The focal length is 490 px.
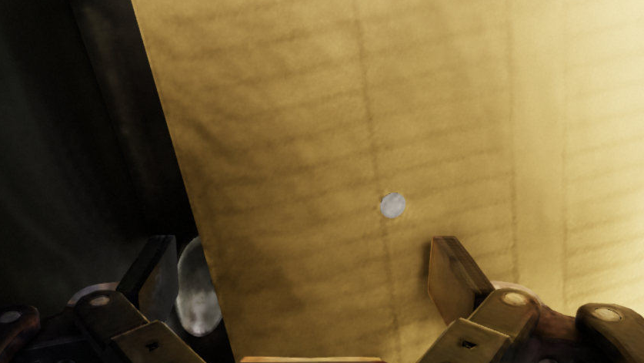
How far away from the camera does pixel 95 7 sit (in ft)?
0.740

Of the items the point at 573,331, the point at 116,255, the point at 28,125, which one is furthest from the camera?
the point at 116,255

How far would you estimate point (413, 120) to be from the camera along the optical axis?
0.512ft

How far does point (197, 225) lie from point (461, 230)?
89 millimetres

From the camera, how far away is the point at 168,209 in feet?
0.863

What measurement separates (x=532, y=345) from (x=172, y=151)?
0.634ft

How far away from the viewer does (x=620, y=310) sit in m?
0.117

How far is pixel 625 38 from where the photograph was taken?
0.541ft

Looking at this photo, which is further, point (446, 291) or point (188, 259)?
point (188, 259)

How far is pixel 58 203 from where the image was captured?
172mm

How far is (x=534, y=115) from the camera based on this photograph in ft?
0.542

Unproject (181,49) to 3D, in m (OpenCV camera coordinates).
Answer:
(-0.039, -0.037, 0.136)

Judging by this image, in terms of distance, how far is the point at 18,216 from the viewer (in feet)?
0.477

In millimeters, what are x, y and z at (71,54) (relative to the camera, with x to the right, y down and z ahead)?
(-111, -56, 213)

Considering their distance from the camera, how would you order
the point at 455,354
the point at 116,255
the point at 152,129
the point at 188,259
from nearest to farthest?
1. the point at 455,354
2. the point at 116,255
3. the point at 152,129
4. the point at 188,259

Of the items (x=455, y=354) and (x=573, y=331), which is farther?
(x=573, y=331)

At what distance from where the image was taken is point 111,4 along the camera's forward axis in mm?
226

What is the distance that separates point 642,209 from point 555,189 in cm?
3.9

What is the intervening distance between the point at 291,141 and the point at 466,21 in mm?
63

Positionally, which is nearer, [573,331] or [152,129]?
[573,331]

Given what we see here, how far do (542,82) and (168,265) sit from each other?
13.1 centimetres

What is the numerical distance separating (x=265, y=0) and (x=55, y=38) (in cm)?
11.5

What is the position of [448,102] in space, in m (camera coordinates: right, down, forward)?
(0.039, -0.024, 0.157)
